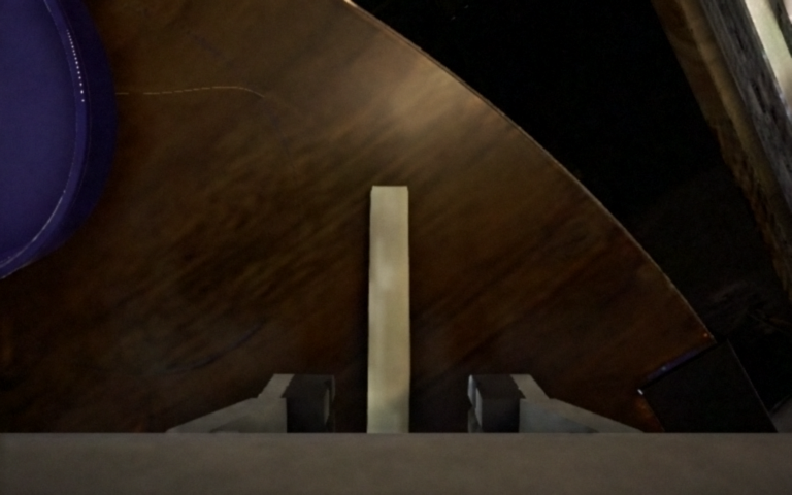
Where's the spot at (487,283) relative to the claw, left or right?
Hmm, right.
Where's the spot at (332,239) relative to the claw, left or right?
Hmm, left.
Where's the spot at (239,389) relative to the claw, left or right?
Hmm, left.
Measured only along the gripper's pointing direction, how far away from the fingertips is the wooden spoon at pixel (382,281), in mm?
I'd say 6 mm.
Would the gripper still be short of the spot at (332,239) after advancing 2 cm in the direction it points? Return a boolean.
false
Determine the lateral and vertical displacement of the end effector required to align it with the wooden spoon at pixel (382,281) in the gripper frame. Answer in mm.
Move the gripper 5 mm left and 30 mm up.
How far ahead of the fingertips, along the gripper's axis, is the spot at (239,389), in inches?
Roughly 0.6 in ahead of the tips.
